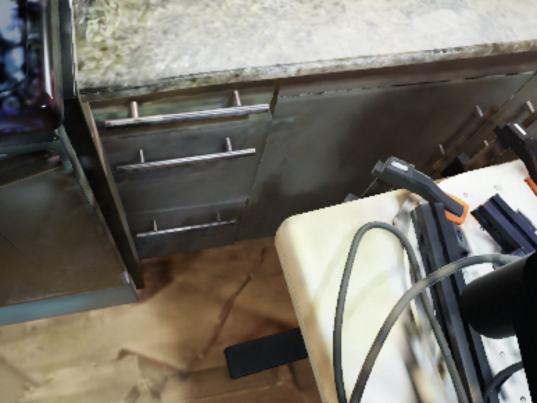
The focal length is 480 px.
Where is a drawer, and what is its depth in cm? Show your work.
Position in the image: (201, 152)
Edge pixels: (113, 178), (263, 153)
Size in pixels = √((263 − 113)² + (178 − 153)²) = 152 px
Real size ≈ 24.2 cm
Depth = focal length × real size / size in pixels = 480 × 24.2 / 152 = 76.4 cm
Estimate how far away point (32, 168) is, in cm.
48.7
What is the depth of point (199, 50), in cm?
54.8
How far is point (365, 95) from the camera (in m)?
0.694
